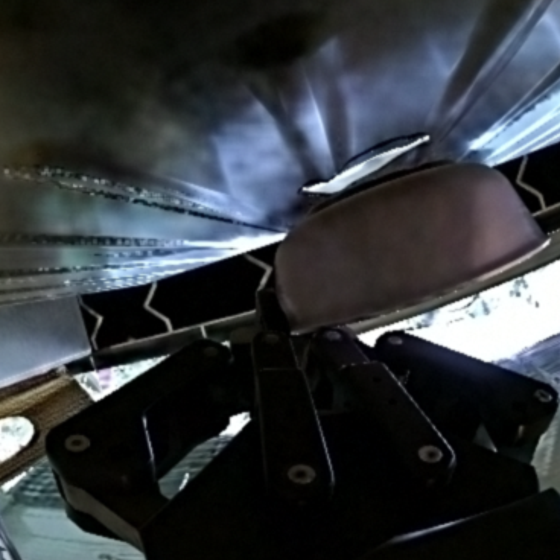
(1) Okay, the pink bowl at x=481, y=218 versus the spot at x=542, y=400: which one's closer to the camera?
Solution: The spot at x=542, y=400, it seems.
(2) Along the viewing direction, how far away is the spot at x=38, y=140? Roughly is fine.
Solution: The camera is 0.03 metres from the spot at x=38, y=140.
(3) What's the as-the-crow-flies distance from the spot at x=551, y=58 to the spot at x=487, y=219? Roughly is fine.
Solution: About 0.06 metres.
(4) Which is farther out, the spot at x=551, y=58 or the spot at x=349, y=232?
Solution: It's the spot at x=349, y=232.
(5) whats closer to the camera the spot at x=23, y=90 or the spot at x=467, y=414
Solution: The spot at x=23, y=90.
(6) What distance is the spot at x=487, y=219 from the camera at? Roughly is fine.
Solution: Looks like 0.12 metres.
